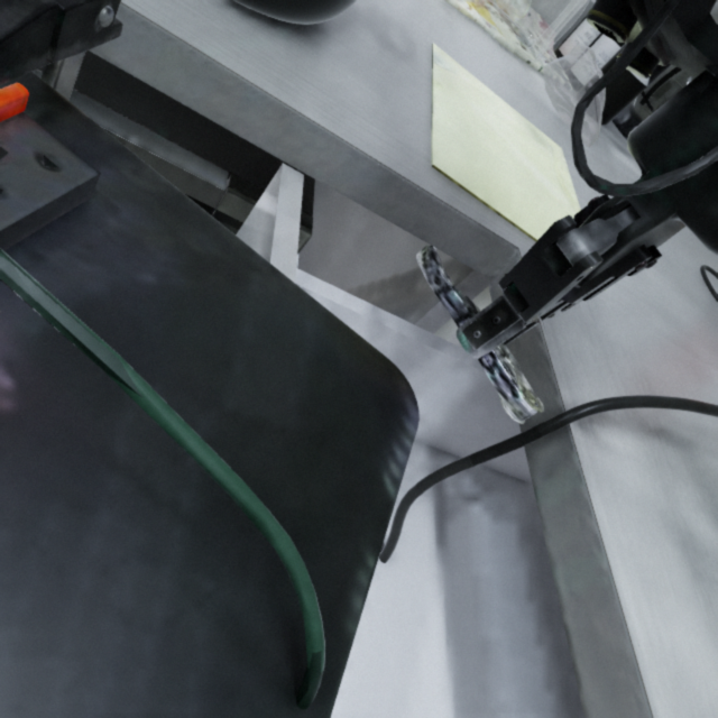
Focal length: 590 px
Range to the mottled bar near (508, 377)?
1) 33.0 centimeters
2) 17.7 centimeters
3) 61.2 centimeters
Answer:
1
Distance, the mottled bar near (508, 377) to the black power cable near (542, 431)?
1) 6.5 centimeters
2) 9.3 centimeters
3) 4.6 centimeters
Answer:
1
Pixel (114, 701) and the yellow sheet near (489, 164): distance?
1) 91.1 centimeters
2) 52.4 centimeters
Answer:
2
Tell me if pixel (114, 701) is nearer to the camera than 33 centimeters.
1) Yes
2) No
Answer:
1
